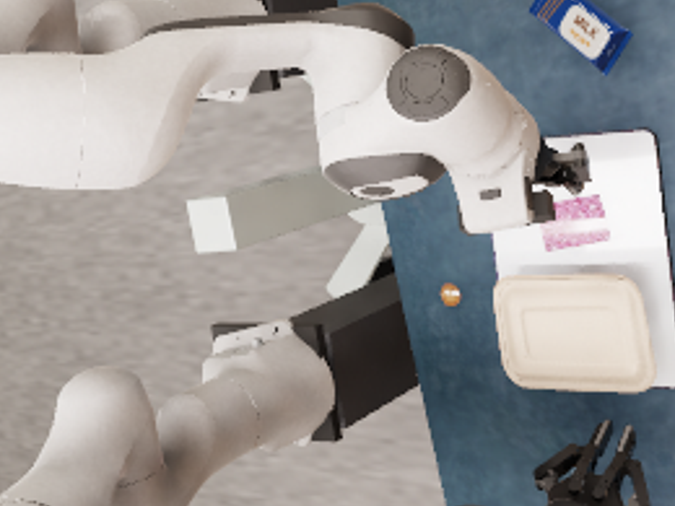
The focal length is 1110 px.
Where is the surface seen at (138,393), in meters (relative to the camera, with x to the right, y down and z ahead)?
(-0.230, 0.163, 1.327)

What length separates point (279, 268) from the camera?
8.465 feet

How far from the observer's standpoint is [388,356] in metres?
1.67

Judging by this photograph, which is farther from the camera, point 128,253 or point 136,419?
point 128,253

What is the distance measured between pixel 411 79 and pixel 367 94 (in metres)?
0.07

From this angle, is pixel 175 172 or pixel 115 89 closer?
pixel 115 89

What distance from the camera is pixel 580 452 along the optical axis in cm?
119.4

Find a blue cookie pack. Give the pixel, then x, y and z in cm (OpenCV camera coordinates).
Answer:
(603, 45), at (29.0, -22.6, 118.6)

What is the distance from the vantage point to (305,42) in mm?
997

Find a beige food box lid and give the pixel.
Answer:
[588, 341]

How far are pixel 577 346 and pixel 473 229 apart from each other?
0.31 m

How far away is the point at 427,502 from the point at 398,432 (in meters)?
0.17

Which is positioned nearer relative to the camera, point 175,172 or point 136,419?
point 136,419

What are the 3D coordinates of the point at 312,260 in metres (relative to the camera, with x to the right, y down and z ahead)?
(-0.054, 0.017, 2.512)

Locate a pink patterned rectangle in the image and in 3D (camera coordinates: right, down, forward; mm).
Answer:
(567, 229), at (270, -27, 1290)

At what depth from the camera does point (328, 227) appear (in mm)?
2462

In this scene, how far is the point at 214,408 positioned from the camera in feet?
4.68

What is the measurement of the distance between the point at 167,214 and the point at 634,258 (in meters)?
1.70

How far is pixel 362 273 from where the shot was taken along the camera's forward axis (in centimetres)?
217.6

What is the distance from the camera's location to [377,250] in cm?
213.9
